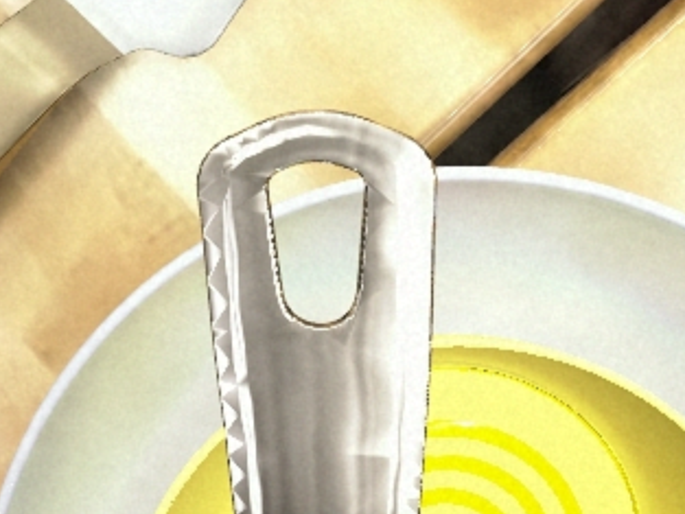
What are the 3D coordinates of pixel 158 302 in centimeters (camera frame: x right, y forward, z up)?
(-3.3, 19.7, -0.8)

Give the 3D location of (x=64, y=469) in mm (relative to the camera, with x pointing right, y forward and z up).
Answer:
(-51, 206, -39)

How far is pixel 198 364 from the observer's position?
21.8 centimetres

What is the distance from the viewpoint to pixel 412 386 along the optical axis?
0.096 m

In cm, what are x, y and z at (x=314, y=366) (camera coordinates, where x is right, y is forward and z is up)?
(-0.2, 9.6, -1.0)

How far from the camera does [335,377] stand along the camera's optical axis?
96mm

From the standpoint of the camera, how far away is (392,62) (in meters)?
0.263

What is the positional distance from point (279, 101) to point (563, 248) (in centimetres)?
9.0

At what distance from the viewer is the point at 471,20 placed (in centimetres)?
26.2

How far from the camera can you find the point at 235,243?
3.75 inches

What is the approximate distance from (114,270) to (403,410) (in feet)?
0.608

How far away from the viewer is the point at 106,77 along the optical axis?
0.268 meters

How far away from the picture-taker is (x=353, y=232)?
0.204m

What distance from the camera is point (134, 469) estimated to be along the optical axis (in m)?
0.222
